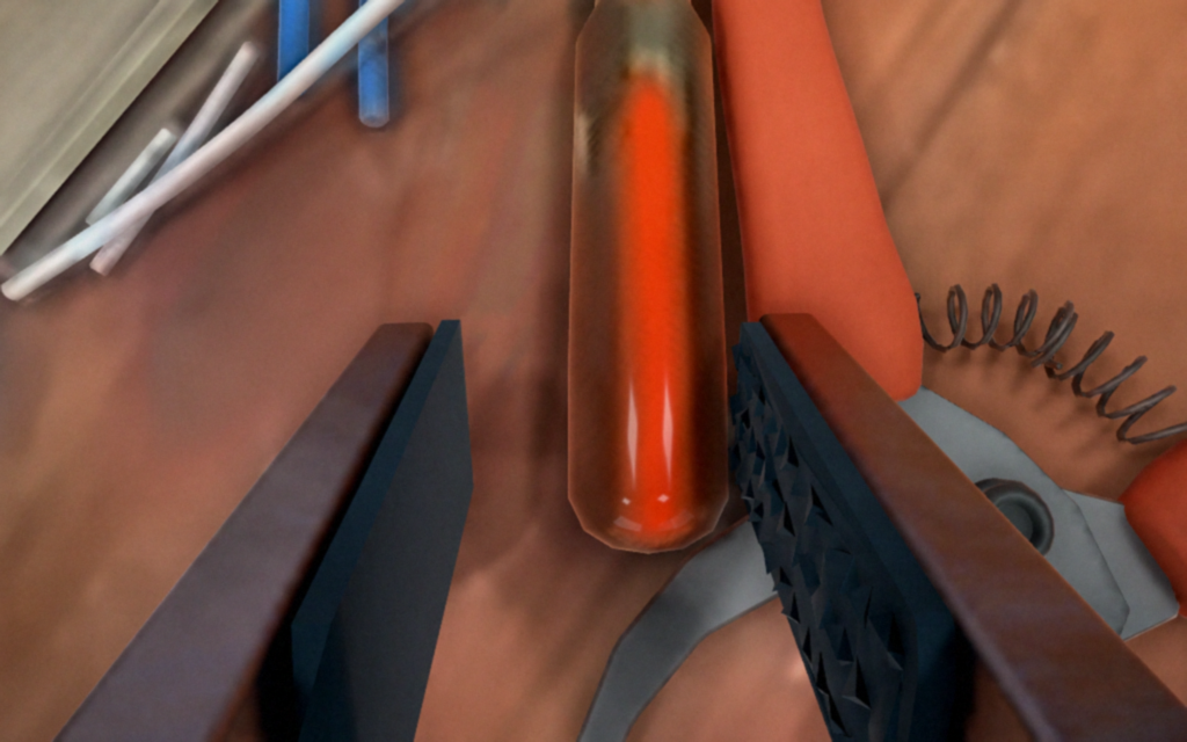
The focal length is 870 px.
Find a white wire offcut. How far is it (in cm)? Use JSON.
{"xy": [165, 142], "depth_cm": 11.4}
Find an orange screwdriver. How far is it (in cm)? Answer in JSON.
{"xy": [626, 238], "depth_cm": 9.6}
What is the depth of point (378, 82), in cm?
11.4
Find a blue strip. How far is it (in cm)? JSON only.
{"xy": [376, 116], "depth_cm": 11.4}
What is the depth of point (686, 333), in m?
0.094
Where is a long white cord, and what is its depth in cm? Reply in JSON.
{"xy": [333, 53], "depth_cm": 10.4}
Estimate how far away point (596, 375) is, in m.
0.094
